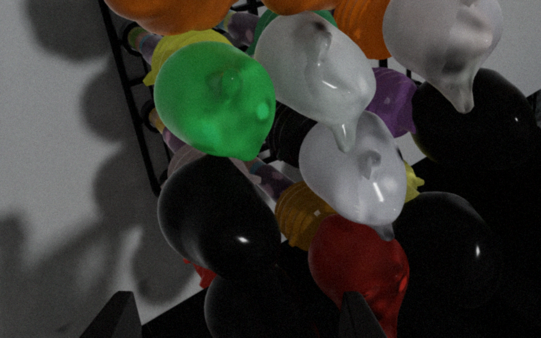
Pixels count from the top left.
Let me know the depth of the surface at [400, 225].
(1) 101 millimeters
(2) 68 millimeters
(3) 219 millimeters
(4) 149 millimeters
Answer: (3)
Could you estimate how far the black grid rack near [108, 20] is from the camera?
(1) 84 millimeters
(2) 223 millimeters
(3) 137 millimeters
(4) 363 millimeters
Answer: (2)
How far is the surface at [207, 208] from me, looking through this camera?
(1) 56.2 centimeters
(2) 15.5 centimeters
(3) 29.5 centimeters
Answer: (2)
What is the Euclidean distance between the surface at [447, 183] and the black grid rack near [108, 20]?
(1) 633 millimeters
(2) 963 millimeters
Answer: (2)
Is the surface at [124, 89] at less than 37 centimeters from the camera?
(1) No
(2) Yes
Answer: (2)
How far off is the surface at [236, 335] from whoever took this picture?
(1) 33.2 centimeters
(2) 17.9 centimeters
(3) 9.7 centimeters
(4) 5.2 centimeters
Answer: (2)
